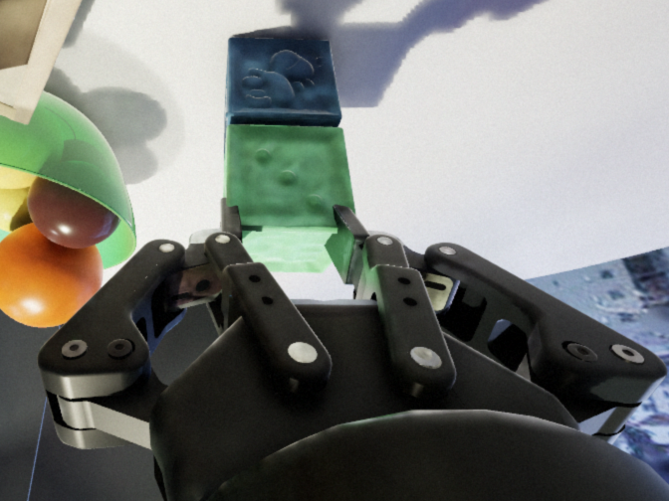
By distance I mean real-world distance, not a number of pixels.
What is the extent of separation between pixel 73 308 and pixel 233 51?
0.180 m

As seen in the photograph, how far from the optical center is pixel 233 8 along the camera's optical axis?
0.570 ft

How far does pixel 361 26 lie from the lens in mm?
203

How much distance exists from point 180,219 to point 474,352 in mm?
324

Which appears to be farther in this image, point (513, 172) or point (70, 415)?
point (513, 172)

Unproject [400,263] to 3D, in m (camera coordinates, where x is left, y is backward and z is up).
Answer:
(-0.015, -0.129, -0.003)

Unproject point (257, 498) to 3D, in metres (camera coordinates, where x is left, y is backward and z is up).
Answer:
(0.010, -0.045, -0.028)

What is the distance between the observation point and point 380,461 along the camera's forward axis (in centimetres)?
4.5

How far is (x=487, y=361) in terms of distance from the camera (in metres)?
0.102

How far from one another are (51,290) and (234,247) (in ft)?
0.503

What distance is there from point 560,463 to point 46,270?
0.767 feet

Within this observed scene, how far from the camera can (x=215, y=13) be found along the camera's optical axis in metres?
0.173

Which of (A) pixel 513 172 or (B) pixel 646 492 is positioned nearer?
(B) pixel 646 492

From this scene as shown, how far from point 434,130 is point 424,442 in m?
0.277

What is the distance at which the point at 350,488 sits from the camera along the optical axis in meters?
0.043

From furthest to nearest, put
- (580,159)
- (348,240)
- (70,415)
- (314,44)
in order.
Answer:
(580,159) > (314,44) > (348,240) > (70,415)

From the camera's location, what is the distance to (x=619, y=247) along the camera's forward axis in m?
0.575

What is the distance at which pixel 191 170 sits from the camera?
28.7 centimetres

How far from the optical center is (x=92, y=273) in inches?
8.24

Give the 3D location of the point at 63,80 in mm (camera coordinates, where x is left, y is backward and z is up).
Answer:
(161, -182, 102)

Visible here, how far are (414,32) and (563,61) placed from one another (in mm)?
93

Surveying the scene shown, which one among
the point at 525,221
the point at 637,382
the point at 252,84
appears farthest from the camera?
the point at 525,221

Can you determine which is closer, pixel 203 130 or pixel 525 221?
pixel 203 130
